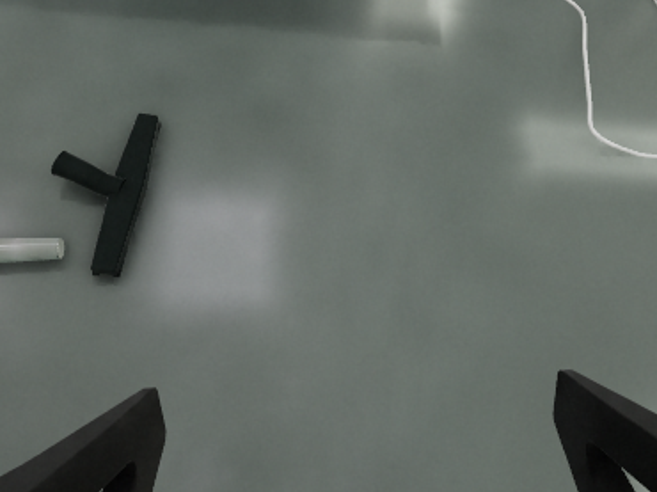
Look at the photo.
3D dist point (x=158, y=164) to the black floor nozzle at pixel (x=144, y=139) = 4.6 cm
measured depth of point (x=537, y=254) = 83.8 cm
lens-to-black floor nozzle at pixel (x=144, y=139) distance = 77.2 cm
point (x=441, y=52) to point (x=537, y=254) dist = 48.4 cm
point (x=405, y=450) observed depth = 68.4 cm
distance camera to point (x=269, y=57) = 92.1 cm
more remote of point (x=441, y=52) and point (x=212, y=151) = Point (x=441, y=52)
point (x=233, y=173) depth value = 80.8 cm
